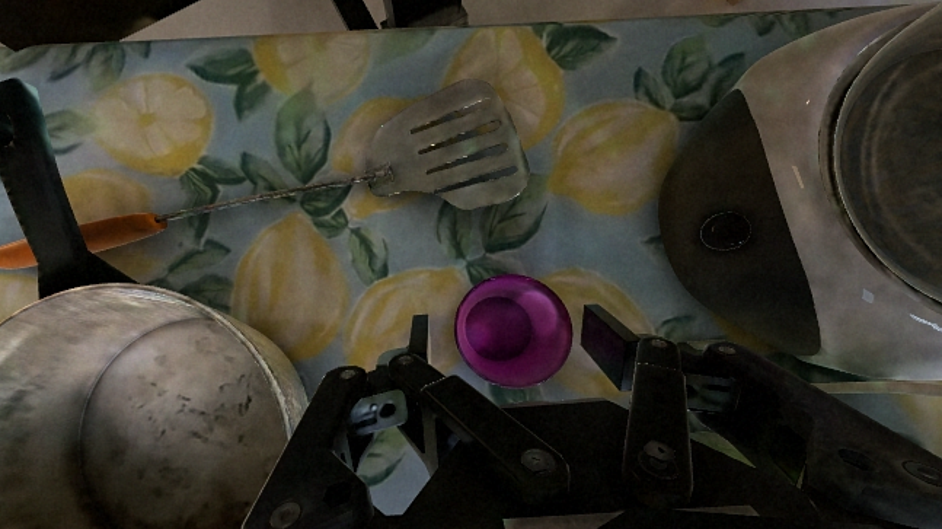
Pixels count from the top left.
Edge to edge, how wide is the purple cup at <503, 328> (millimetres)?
Approx. 52 millimetres.
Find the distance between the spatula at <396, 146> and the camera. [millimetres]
Approx. 200 millimetres.
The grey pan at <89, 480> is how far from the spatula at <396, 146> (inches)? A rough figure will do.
Approx. 10 inches.
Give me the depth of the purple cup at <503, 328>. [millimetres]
Approx. 202 millimetres.
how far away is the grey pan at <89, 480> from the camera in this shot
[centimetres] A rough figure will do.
Approx. 20 centimetres.
